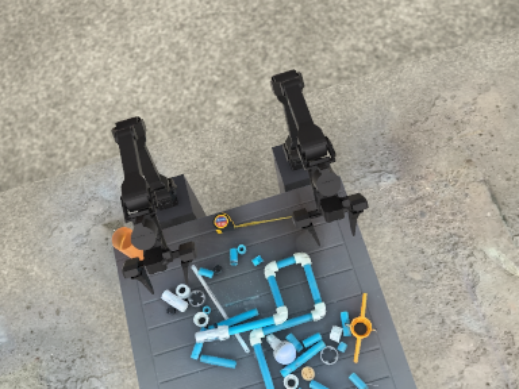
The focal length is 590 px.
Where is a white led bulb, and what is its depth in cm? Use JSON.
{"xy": [285, 351], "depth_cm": 161.9}
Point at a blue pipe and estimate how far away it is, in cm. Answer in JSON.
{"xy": [231, 365], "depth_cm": 166.4}
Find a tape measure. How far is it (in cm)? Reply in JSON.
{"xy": [220, 223], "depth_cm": 180.8}
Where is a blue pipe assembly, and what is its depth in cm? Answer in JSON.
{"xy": [225, 334], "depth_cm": 166.2}
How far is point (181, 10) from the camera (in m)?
3.076
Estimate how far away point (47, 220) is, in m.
2.752
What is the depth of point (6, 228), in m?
2.765
